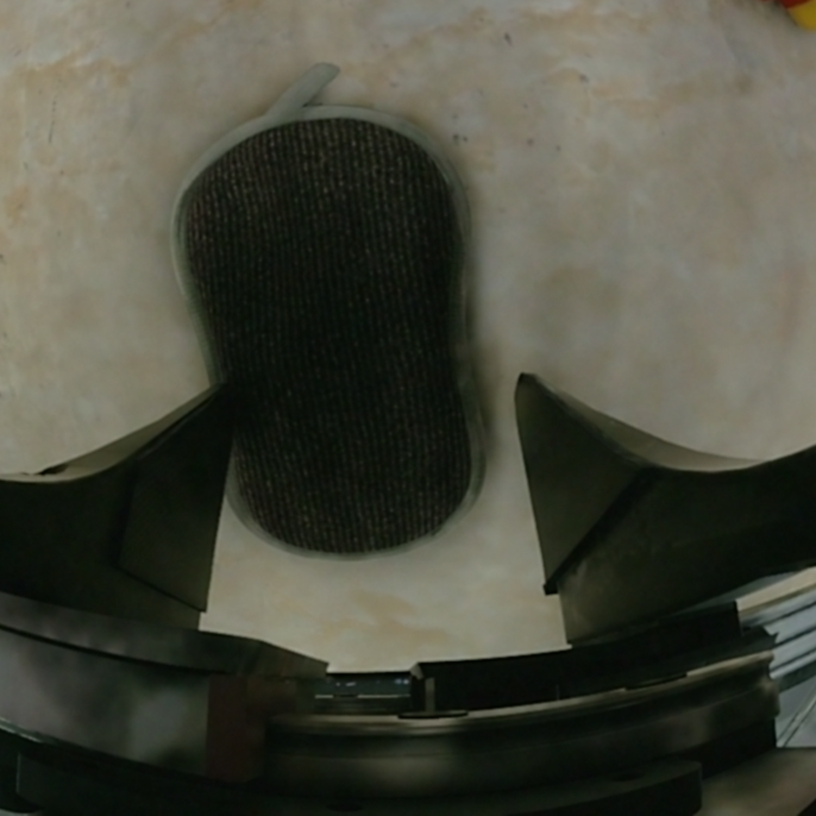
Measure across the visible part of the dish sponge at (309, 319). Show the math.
True span ≈ 8.6 cm
Edge pixels: (199, 345), (466, 284)
Apparent span = sqrt((466 - 199)^2 + (345 - 284)^2) = 274 px
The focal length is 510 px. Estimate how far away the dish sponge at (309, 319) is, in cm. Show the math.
Depth = focal length * true span / apparent span = 510 * 8.6 / 274 = 16.0 cm
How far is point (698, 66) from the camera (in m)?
0.142
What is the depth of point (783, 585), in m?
0.206
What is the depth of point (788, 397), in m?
0.176
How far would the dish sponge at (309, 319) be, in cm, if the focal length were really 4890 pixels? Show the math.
Depth = focal length * true span / apparent span = 4890 * 8.6 / 274 = 153.5 cm
